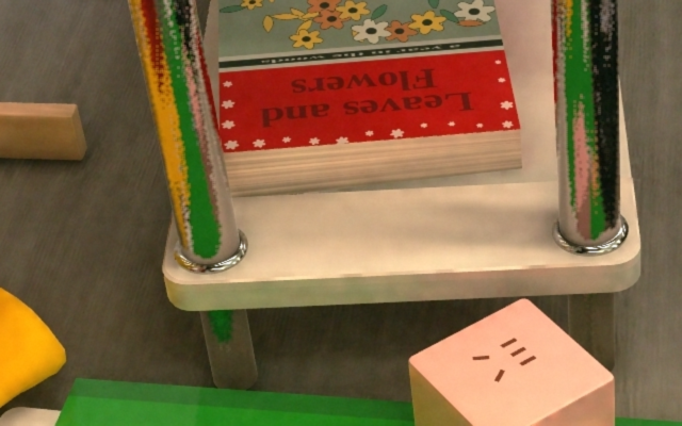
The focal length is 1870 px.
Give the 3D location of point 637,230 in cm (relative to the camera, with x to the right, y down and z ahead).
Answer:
(12.3, 0.7, 77.4)

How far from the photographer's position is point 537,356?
72.9cm

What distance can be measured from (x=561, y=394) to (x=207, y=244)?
16.2cm

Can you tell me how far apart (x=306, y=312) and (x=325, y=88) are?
0.108 m

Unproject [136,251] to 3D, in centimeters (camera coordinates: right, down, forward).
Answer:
(-10.0, 1.9, 91.6)

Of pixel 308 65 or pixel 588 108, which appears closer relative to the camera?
pixel 588 108

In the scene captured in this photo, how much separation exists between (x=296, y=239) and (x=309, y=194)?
0.030m

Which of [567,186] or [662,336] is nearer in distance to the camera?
[567,186]

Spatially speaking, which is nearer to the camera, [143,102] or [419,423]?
[419,423]

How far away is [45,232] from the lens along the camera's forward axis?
934 millimetres

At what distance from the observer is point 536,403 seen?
2.328ft

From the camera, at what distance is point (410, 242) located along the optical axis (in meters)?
0.782

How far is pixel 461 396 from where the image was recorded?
71.6 centimetres

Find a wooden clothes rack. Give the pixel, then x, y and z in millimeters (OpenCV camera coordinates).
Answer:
(53, 121), at (-148, -47, 960)

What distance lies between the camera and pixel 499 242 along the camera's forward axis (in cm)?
77.7

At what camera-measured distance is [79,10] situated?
108.8 centimetres

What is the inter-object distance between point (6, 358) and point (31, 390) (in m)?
0.050

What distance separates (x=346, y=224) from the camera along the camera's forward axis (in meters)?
0.796
